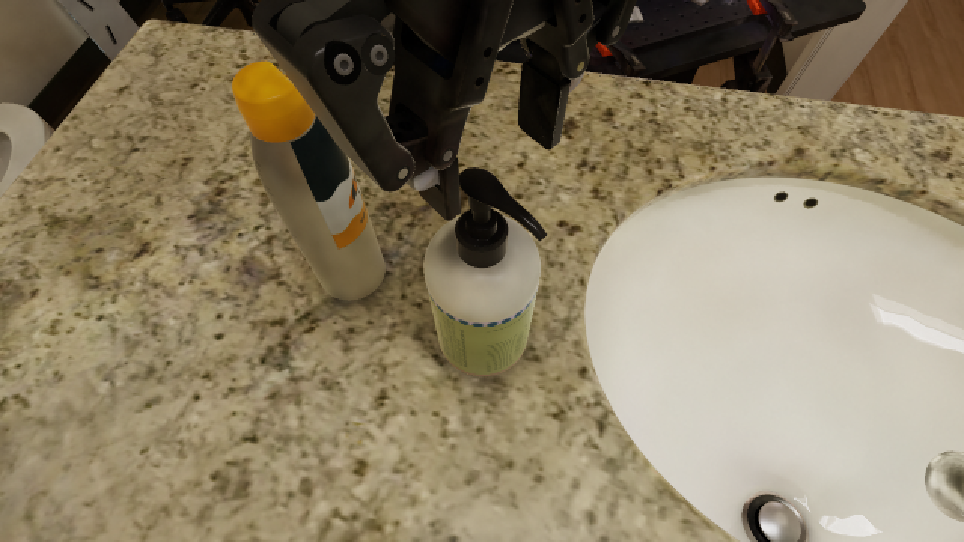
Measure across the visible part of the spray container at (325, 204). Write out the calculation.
True size ≈ 5.0 cm
Endpoints: (285, 225), (359, 188)
Apparent size = √((359 − 285)² + (225 − 188)²) = 83 px
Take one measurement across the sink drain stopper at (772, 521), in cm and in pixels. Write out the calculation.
True size ≈ 3.7 cm
Endpoints: (758, 521), (799, 521)
Apparent size = 799 − 758 = 41 px
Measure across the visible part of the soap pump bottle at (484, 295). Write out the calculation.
True size ≈ 5.9 cm
Endpoints: (429, 295), (535, 295)
Apparent size = 535 − 429 = 106 px
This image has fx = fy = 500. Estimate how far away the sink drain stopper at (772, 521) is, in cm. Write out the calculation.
Distance from the camera = focal length × true size / apparent size = 500 × 3.7 / 41 = 45.1 cm
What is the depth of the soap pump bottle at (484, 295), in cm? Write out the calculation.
Distance from the camera = focal length × true size / apparent size = 500 × 5.9 / 106 = 27.8 cm
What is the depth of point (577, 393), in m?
0.358
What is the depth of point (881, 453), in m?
0.471
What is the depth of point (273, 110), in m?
0.235
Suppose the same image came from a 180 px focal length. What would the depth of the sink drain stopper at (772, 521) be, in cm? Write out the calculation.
Distance from the camera = focal length × true size / apparent size = 180 × 3.7 / 41 = 16.2 cm
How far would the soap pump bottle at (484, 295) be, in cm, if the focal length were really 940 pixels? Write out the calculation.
Distance from the camera = focal length × true size / apparent size = 940 × 5.9 / 106 = 52.3 cm
